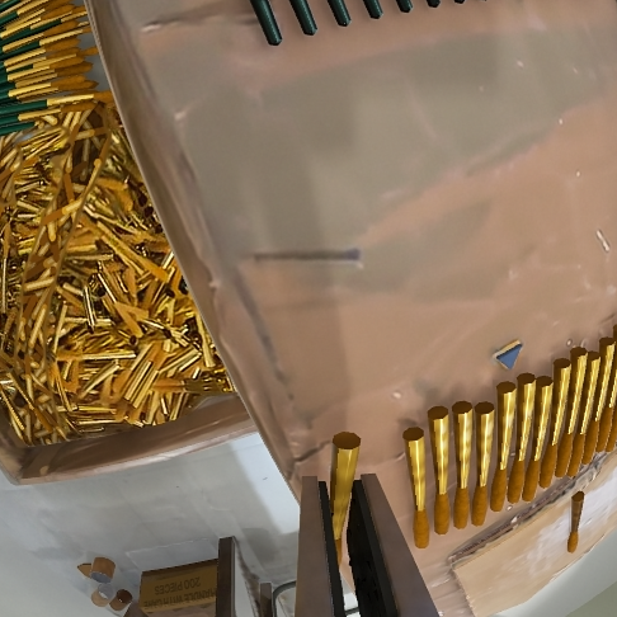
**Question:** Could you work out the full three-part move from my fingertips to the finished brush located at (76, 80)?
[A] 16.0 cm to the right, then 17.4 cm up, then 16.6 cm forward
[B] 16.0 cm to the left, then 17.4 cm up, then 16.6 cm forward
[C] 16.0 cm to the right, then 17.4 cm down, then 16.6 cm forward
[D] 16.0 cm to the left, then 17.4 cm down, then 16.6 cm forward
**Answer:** B

